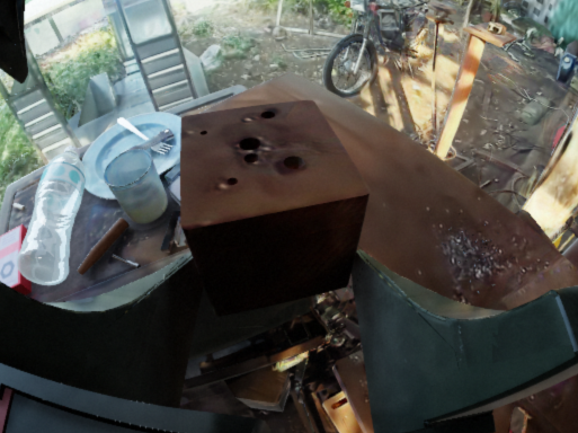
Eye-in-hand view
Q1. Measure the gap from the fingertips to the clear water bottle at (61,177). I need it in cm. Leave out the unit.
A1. 43

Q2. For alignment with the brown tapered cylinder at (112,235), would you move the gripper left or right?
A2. left

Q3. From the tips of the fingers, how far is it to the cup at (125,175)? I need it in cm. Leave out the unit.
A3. 38

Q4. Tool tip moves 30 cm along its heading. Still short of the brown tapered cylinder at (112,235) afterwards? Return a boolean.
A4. False

